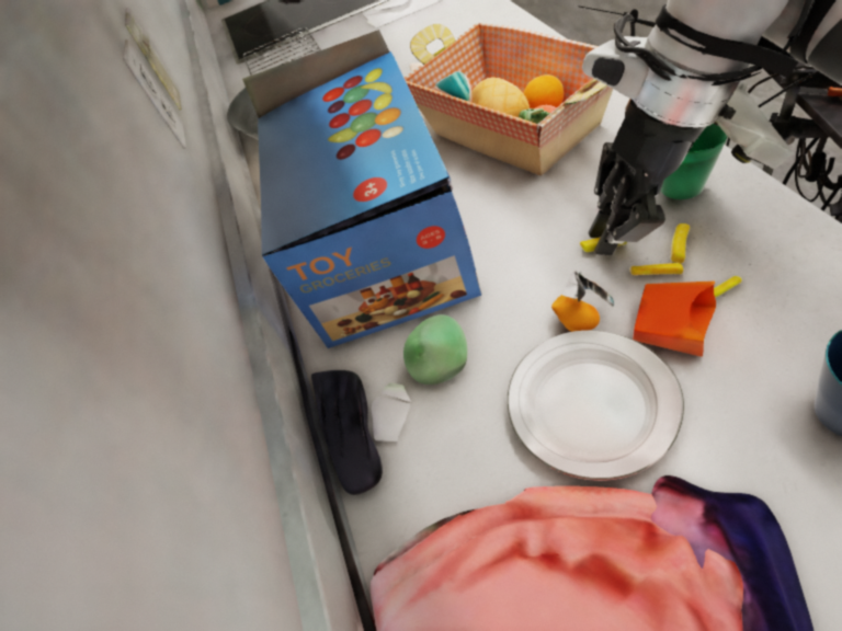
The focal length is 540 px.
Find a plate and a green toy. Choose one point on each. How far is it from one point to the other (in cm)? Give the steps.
Plate: at (610, 411), depth ~ 51.7 cm
Green toy: at (442, 336), depth ~ 54.5 cm
Offset across the image ~ 17.5 cm
Depth offset = 54.5 - 51.7 = 2.8 cm
Total distance = sqrt(offset across the image**2 + depth offset**2) = sqrt(17.5**2 + 2.8**2) = 17.7 cm
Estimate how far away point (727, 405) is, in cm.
49.7
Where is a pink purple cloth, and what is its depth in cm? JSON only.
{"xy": [781, 604], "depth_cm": 38.3}
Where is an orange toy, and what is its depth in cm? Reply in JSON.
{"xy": [576, 316], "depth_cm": 55.2}
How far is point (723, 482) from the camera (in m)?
0.458
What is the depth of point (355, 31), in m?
1.186
